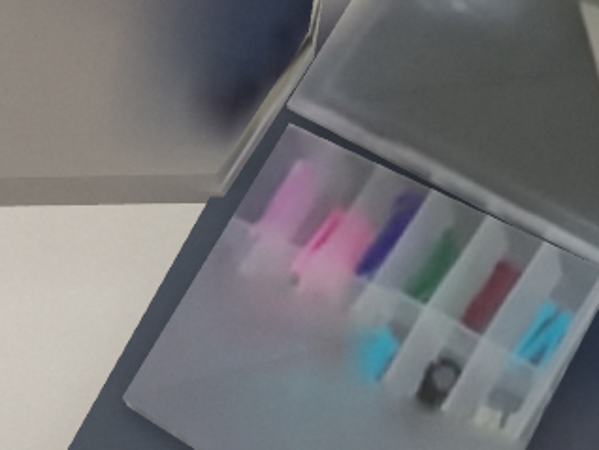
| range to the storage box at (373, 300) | 2.2 m. |
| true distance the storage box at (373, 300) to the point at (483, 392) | 0.1 m. |
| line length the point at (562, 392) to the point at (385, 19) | 0.3 m. |
